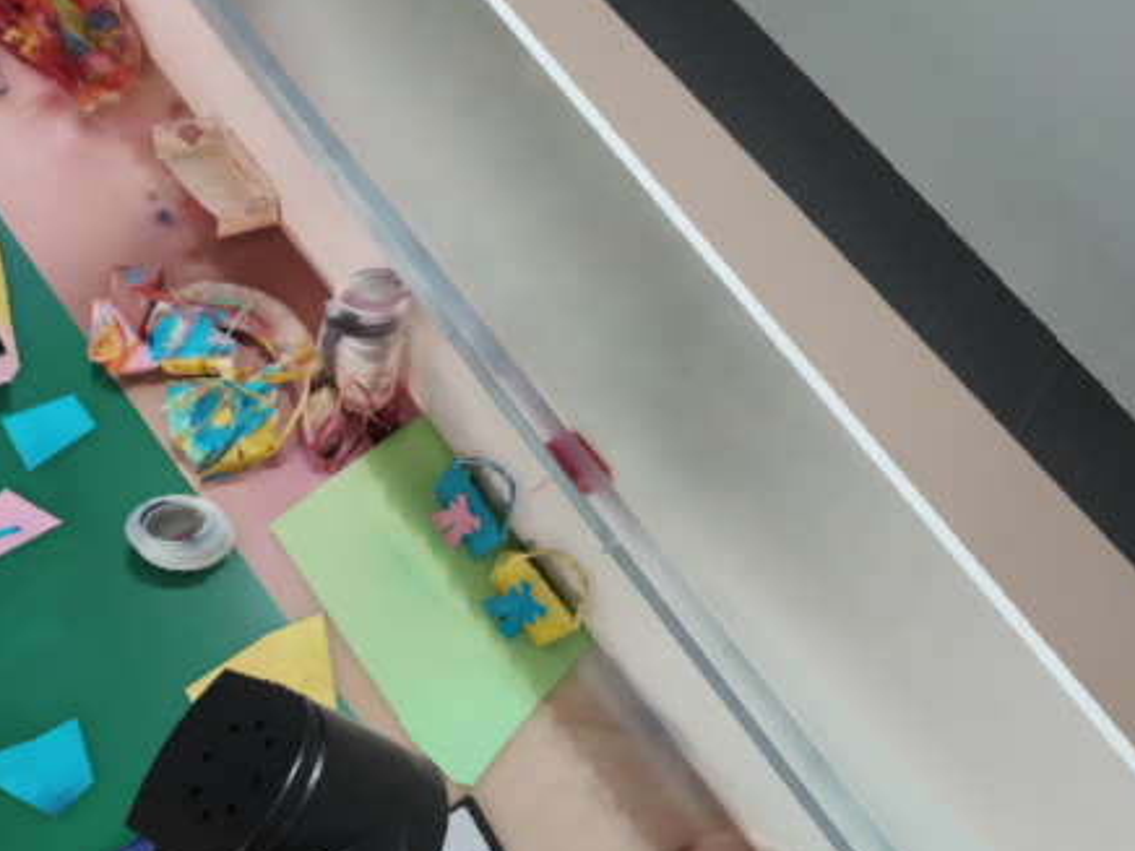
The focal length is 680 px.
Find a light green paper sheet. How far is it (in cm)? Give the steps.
Pixel: (469, 716)
Edge pixels: (338, 471), (525, 717)
Size in pixels = sqrt((525 - 338)^2 + (717 - 471)^2) = 309 px
Physical size: about 37.4 cm
Depth = focal length * physical size / size in pixels = 680 * 37.4 / 309 = 82.3 cm
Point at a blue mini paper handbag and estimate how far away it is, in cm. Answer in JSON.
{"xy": [469, 511], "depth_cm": 84.8}
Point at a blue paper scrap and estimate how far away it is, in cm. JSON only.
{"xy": [42, 441], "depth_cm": 74.3}
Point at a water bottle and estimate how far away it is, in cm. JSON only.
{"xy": [370, 357], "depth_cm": 76.2}
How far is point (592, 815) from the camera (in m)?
0.79
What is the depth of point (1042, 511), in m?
1.28
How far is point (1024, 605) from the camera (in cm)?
117.3
